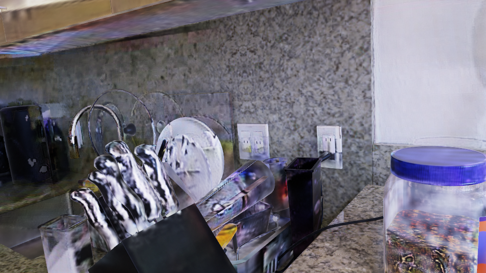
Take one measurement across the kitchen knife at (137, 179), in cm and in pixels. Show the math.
Actual span ~ 2.6 cm
Opposite edges: (128, 185), (144, 176)
Apparent span = sqrt((144 - 128)**2 + (185 - 176)**2) = 18 px
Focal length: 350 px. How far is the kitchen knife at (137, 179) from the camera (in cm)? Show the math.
Distance from the camera = focal length * actual span / apparent span = 350 * 2.6 / 18 = 50.6 cm
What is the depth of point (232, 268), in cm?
52.4
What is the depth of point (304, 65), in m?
0.92
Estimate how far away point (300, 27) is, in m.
0.90
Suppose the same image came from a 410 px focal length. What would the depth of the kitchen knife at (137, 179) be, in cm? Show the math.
Distance from the camera = focal length * actual span / apparent span = 410 * 2.6 / 18 = 59.2 cm
